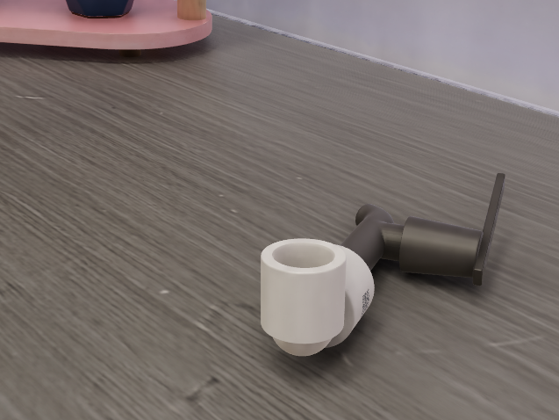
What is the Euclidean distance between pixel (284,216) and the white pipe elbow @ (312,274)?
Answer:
15.7 cm
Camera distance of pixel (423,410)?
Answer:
27.5 cm
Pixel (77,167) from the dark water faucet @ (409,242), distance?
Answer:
23.3 cm
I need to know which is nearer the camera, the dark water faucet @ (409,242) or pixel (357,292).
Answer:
pixel (357,292)
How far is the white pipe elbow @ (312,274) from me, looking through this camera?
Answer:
25.9 cm
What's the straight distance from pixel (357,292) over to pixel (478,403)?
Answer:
6.6 cm
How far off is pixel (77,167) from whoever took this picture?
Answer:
46.3 cm
